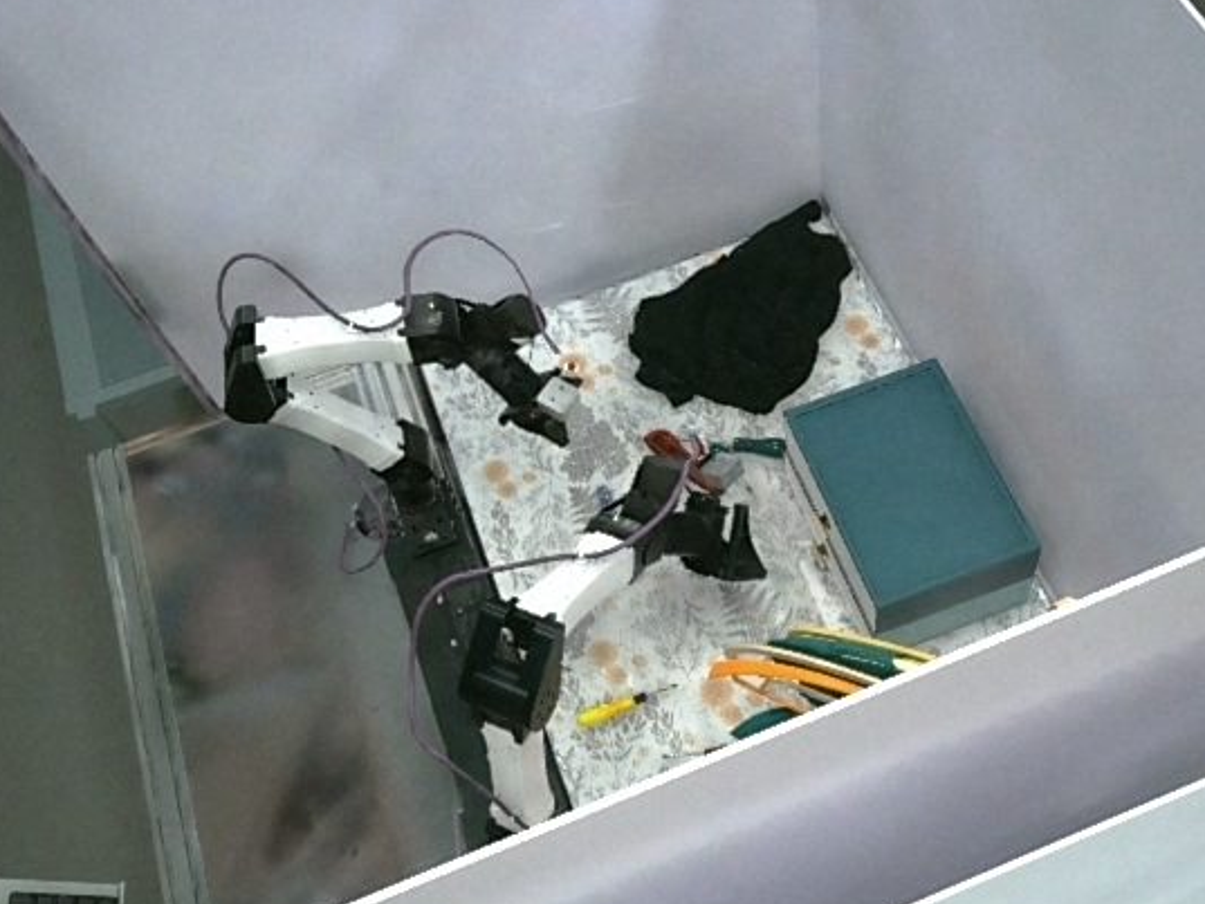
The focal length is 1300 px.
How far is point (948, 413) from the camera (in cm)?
178.4
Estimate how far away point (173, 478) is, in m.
2.04
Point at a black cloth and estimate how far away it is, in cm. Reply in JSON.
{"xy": [757, 351], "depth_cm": 201.6}
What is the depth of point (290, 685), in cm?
185.8
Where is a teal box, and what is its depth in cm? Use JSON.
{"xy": [903, 452], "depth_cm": 176.1}
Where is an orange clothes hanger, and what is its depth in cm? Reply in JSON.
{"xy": [755, 665], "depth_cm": 129.2}
